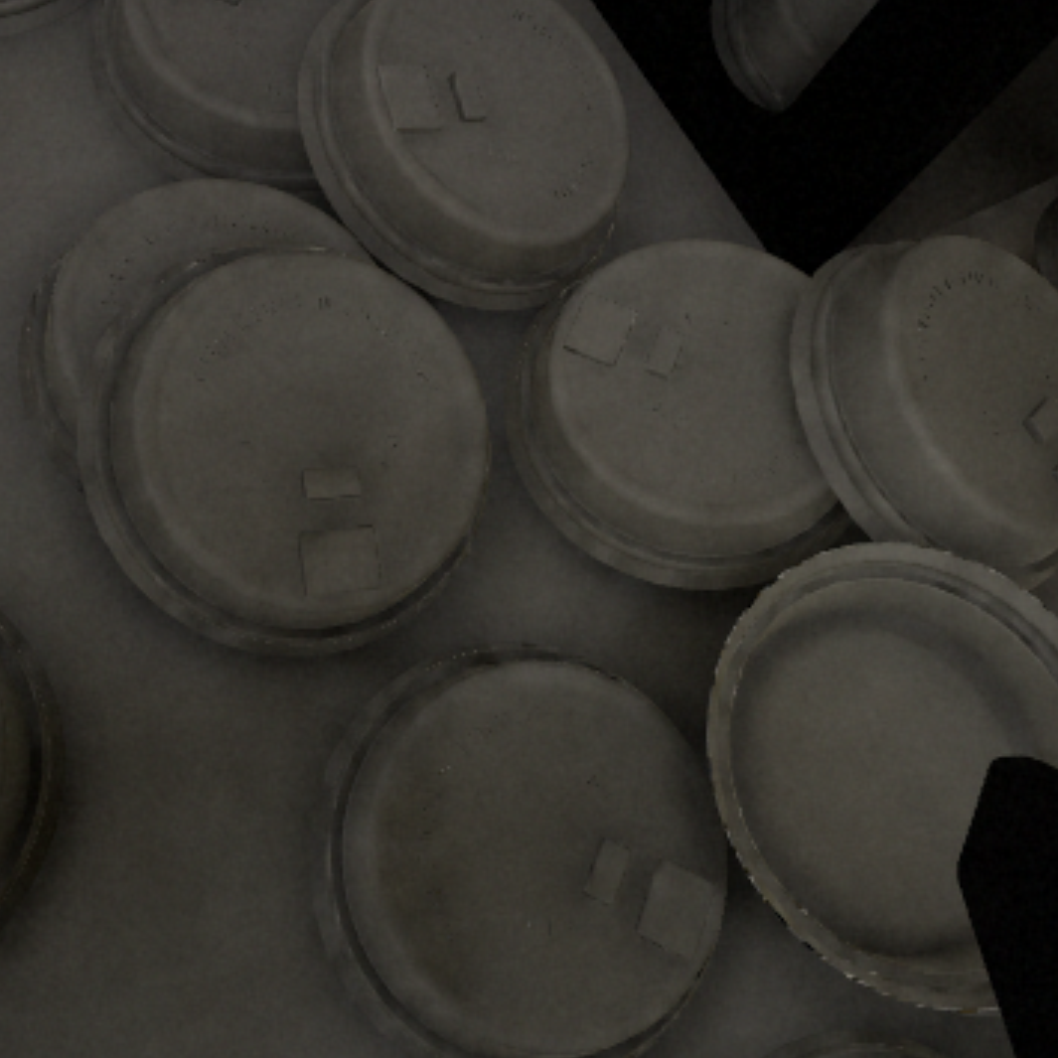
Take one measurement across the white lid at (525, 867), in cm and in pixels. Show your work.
True span ≈ 7.7 cm
Edge pixels: (309, 867), (726, 867)
Span in the image = 726 − 309 = 417 px
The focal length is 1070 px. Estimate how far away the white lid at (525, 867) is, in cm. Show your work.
Distance from the camera = focal length × true span / span in the image = 1070 × 7.7 / 417 = 19.8 cm
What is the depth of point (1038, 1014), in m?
0.08
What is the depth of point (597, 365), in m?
0.23
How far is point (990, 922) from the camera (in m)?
0.09
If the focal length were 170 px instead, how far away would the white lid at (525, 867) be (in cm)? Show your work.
Distance from the camera = focal length × true span / span in the image = 170 × 7.7 / 417 = 3.1 cm
